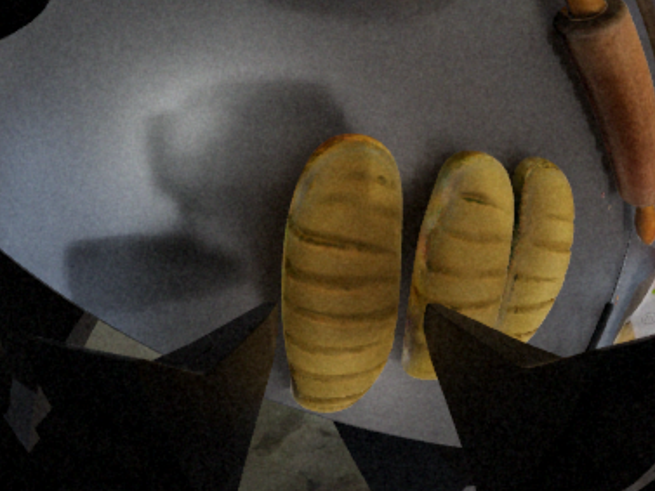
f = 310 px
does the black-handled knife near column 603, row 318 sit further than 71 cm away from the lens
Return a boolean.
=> False
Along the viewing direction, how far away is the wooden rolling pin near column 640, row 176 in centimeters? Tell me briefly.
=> Estimated at 16.7 cm.
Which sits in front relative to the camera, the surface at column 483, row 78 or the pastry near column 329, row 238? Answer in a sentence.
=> The pastry near column 329, row 238 is in front.
